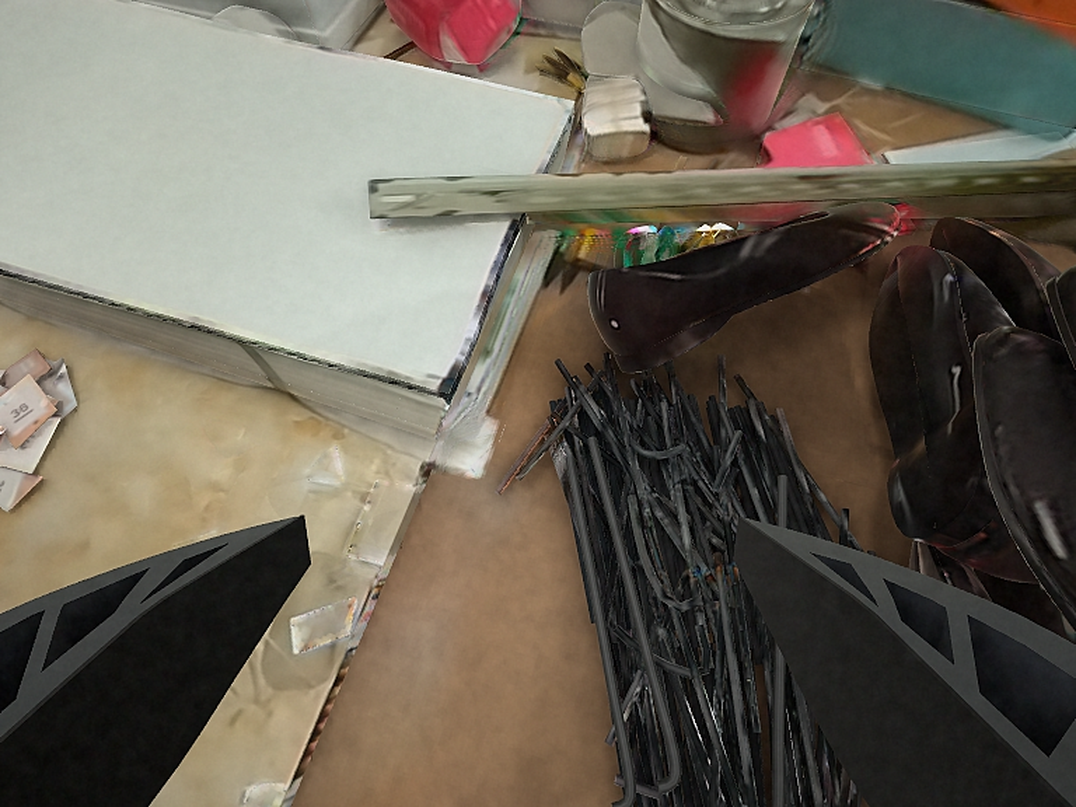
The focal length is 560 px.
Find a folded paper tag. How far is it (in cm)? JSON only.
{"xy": [20, 415], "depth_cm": 38.3}
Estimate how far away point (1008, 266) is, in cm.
35.0
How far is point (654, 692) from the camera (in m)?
0.295
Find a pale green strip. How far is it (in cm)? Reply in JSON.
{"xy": [661, 191], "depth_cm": 39.3}
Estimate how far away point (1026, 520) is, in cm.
22.7
